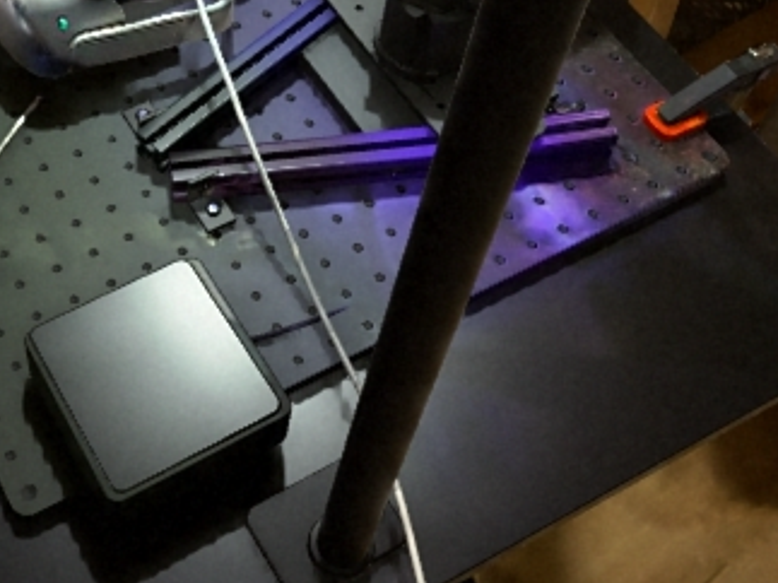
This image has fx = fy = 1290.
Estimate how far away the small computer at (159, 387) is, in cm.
74.7
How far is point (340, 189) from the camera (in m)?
0.864
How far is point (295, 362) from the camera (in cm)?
78.7
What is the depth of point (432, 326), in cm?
49.5
